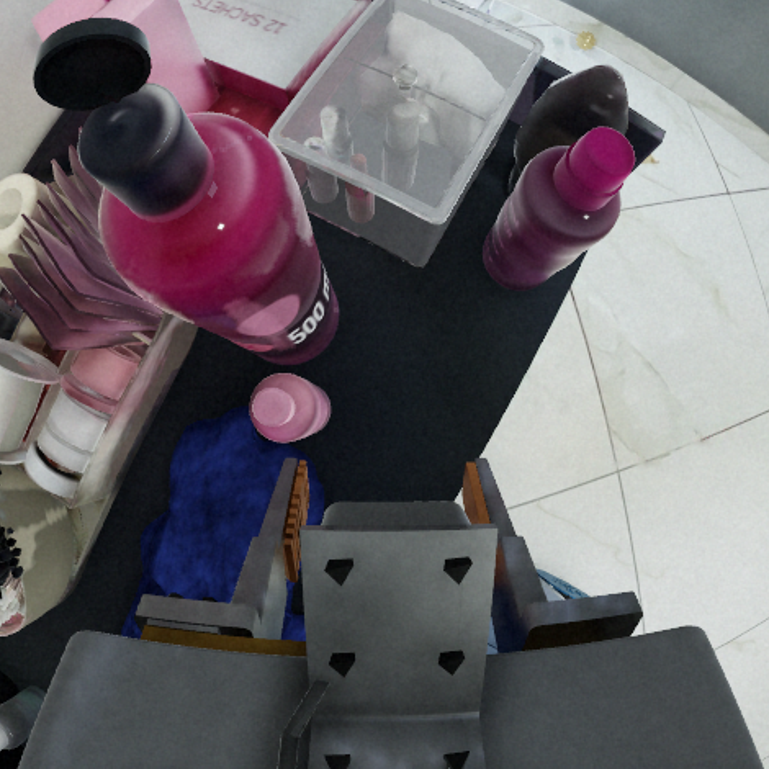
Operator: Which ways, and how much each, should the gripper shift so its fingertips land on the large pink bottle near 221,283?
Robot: Left 47 mm, up 63 mm, forward 8 mm.
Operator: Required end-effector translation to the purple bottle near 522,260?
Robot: Right 79 mm, up 33 mm, forward 144 mm.
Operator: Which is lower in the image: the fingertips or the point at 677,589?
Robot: The point at 677,589.
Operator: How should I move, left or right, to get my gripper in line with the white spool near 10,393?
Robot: Left.
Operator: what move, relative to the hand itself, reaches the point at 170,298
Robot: Left 63 mm, up 60 mm, forward 7 mm.
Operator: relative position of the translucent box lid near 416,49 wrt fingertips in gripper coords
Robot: Right 20 mm, up 150 mm, forward 180 mm.
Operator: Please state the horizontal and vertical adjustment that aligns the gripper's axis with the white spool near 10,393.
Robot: Left 213 mm, down 17 mm.
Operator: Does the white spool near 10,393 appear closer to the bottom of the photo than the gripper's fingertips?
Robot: No.
